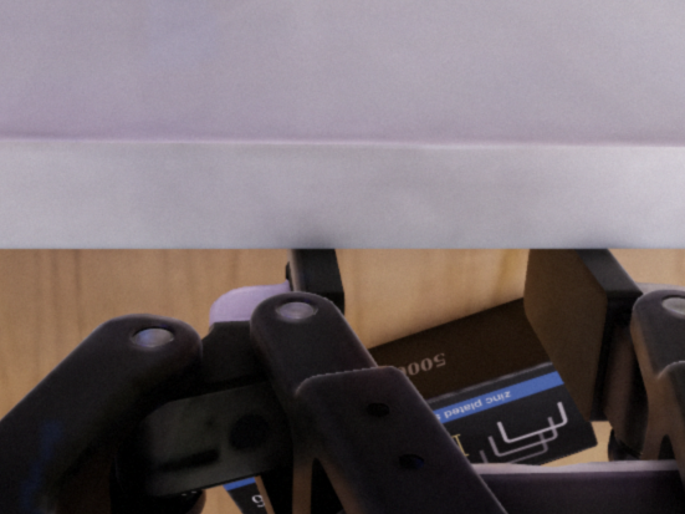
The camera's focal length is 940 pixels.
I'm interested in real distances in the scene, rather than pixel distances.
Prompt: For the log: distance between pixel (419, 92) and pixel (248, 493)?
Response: Approx. 17.0 cm

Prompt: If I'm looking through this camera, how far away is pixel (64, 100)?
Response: Approx. 14.1 cm

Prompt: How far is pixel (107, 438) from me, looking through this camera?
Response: Approx. 10.0 cm

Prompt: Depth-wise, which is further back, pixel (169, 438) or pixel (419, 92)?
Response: Pixel (419, 92)

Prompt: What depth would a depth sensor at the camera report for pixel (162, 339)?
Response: Approx. 11.5 cm

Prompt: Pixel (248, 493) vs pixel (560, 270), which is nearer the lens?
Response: Pixel (560, 270)

